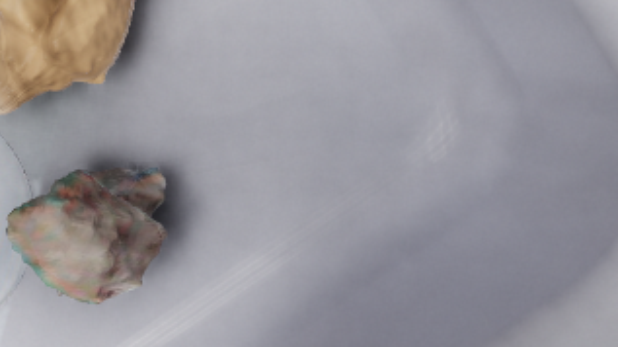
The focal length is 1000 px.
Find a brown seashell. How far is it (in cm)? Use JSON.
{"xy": [78, 8], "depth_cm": 20.4}
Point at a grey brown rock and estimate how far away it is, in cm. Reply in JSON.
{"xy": [100, 232], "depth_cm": 21.2}
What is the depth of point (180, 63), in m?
0.23
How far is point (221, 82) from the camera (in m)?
0.23
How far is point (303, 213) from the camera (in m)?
0.24
